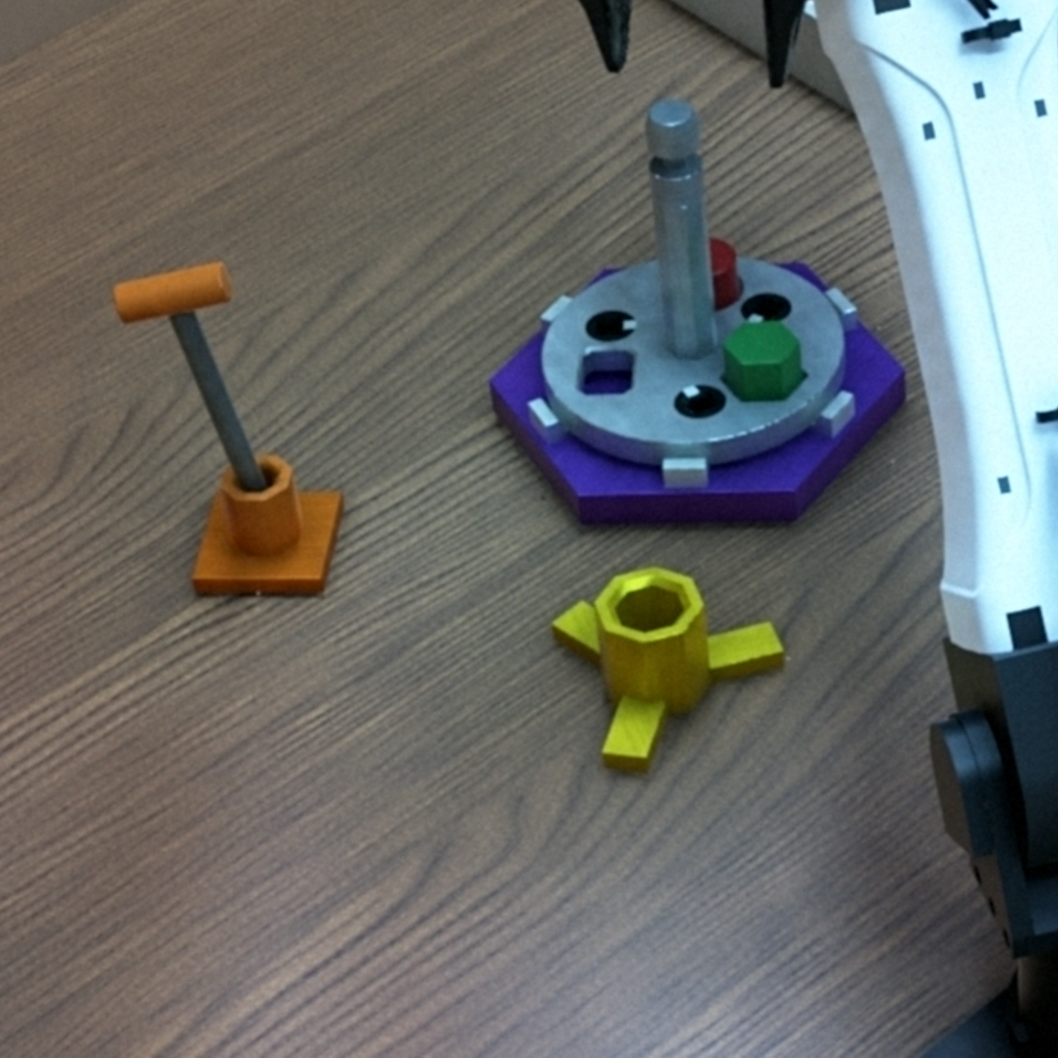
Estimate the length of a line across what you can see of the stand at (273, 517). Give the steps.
Actual span ≈ 4.9 cm
Edge pixels: (256, 591), (286, 463)
Span in the image = √((286 − 256)² + (591 − 463)²) = 131 px
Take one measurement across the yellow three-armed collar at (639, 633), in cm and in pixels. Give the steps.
Actual span ≈ 5.1 cm
Edge pixels: (605, 590), (695, 704)
Span in the image = √((695 − 605)² + (704 − 590)²) = 145 px
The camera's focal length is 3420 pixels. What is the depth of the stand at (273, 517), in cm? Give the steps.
Distance = focal length × actual span ÷ span in the image = 3420 × 4.9 ÷ 131 = 127.9 cm
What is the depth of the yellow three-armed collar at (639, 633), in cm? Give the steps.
Distance = focal length × actual span ÷ span in the image = 3420 × 5.1 ÷ 145 = 120.3 cm
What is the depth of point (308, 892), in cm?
115.7
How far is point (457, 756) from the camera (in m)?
1.20
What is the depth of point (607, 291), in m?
1.34
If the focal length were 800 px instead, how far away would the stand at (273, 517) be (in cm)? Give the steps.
Distance = focal length × actual span ÷ span in the image = 800 × 4.9 ÷ 131 = 29.9 cm
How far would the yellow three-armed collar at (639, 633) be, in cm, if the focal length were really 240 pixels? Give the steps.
Distance = focal length × actual span ÷ span in the image = 240 × 5.1 ÷ 145 = 8.4 cm
